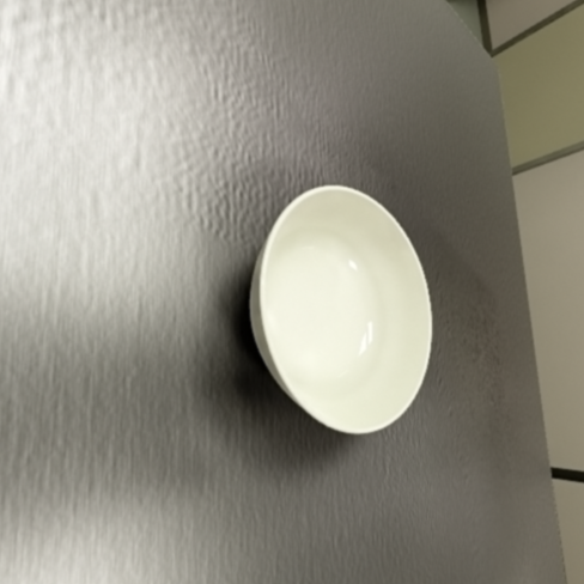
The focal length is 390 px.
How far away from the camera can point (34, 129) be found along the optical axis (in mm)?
183

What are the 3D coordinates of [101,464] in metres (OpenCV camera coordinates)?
(-0.077, 0.072, 0.175)

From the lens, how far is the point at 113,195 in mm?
197

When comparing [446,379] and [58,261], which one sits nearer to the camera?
[58,261]

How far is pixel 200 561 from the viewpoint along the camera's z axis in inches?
7.53

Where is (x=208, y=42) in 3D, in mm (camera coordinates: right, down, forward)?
(-47, -150, 245)

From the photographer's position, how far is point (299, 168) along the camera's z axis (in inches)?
10.81

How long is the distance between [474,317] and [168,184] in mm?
336

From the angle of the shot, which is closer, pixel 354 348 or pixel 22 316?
pixel 22 316

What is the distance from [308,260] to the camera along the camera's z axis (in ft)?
0.816

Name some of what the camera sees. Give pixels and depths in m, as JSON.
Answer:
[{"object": "white bowl", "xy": [364, 353], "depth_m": 0.261}]

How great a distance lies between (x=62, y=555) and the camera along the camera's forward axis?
0.535 ft

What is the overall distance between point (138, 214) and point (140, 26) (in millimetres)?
103

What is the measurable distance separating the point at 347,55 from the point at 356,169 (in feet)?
0.345

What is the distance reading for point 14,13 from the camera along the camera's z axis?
0.611ft

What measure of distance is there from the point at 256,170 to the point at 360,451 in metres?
0.201

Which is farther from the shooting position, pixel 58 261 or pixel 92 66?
pixel 92 66

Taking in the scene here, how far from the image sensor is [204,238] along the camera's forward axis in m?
0.221
